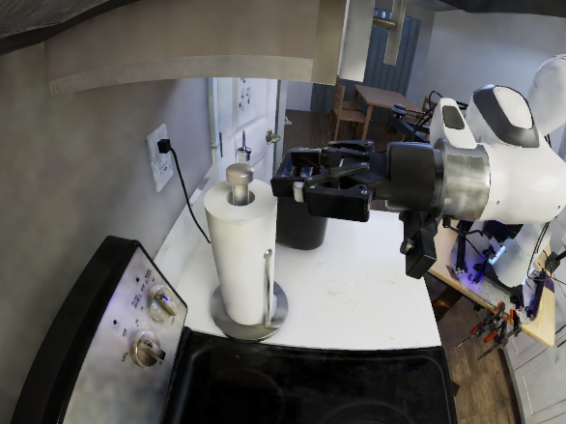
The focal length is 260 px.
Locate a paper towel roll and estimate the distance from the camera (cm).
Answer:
(217, 307), 51.2 cm

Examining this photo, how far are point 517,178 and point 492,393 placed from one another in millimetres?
1774

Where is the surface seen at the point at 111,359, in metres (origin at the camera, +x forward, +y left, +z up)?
(0.207, 0.189, -0.161)

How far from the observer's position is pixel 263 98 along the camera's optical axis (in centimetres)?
102.4

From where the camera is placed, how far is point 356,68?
0.559ft

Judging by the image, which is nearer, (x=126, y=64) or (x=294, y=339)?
(x=126, y=64)

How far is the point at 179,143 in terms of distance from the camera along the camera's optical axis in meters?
0.567

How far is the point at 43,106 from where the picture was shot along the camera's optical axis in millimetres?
184

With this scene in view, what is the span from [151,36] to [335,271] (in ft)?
1.981

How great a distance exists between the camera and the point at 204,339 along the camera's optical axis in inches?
18.30

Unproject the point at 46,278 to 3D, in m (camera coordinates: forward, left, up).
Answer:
(0.216, 0.292, -0.083)

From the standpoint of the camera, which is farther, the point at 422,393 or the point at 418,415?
the point at 422,393

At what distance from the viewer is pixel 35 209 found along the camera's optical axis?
19.8cm

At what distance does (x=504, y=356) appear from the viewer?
3.575 ft

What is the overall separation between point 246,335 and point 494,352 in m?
1.832

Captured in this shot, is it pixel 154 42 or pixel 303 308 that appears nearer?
pixel 154 42

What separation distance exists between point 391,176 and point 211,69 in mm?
186

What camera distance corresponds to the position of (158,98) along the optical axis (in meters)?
0.436
